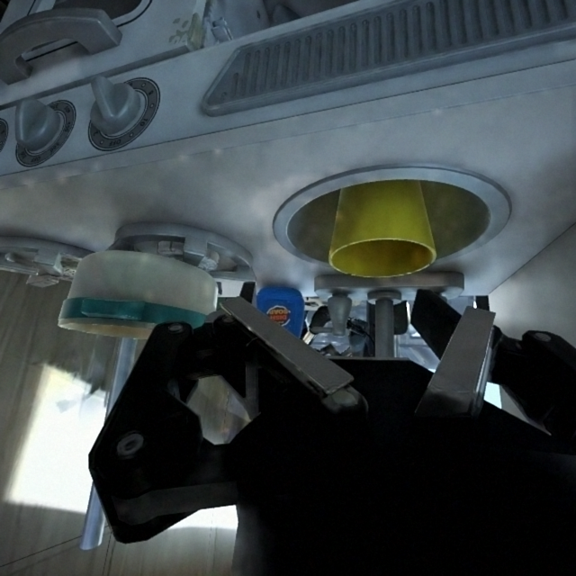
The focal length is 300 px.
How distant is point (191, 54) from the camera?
0.19 metres

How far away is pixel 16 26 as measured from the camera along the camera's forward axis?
21.4 cm

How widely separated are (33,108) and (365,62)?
0.23 meters

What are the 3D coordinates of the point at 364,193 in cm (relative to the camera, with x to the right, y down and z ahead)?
(5.4, -6.6, 20.9)

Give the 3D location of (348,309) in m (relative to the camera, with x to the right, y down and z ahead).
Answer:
(0.069, 0.024, 0.338)

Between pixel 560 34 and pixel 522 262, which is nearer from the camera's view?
pixel 560 34

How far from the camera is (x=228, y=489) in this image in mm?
68

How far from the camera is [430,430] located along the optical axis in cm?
7.3

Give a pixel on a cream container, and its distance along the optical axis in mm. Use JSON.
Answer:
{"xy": [169, 288], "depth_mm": 228}

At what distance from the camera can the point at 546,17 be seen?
0.400 feet

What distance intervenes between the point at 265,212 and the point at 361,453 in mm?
175

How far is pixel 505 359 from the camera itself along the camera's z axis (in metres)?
0.11

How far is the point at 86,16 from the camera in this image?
20.5 centimetres

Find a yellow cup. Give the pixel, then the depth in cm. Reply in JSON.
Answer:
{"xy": [376, 215], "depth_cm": 19.8}

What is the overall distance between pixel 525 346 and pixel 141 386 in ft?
0.44

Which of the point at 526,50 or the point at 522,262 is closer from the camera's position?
the point at 526,50

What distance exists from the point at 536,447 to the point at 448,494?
0.174 feet

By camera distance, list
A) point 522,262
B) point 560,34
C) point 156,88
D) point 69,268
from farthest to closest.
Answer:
point 69,268, point 522,262, point 156,88, point 560,34

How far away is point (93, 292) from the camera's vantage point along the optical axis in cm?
21.5
